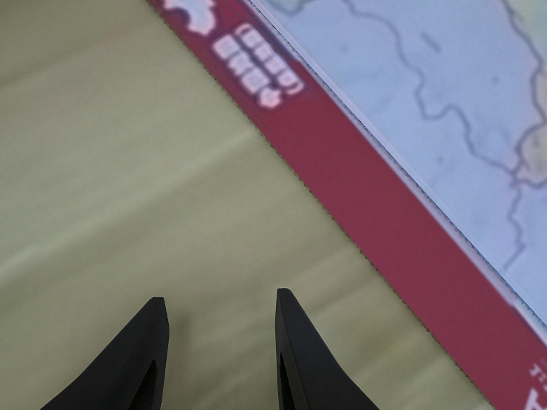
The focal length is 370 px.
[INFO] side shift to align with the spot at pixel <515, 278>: right: 11 centimetres
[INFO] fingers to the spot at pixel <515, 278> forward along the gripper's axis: 4 centimetres
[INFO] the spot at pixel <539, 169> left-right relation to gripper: right
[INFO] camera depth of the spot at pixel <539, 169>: 15 centimetres
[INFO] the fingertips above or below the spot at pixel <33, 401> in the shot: above
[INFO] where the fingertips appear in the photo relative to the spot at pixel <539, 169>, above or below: below
